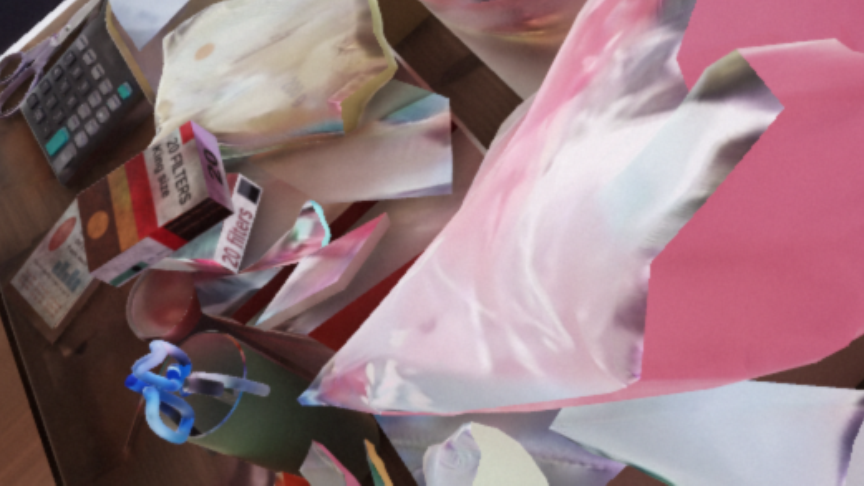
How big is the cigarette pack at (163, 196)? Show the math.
Real span ≈ 9.4 cm
Opposite edges: (84, 247), (221, 160)
Span in pixels = √((221 − 84)² + (247 − 160)²) = 162 px
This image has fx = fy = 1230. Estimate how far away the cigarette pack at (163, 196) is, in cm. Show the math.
Depth = focal length × real span / span in pixels = 1230 × 9.4 / 162 = 71.4 cm
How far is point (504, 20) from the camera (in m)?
0.67
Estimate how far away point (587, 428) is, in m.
0.49
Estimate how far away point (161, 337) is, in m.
0.75
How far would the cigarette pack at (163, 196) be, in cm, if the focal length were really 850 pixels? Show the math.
Depth = focal length × real span / span in pixels = 850 × 9.4 / 162 = 49.3 cm
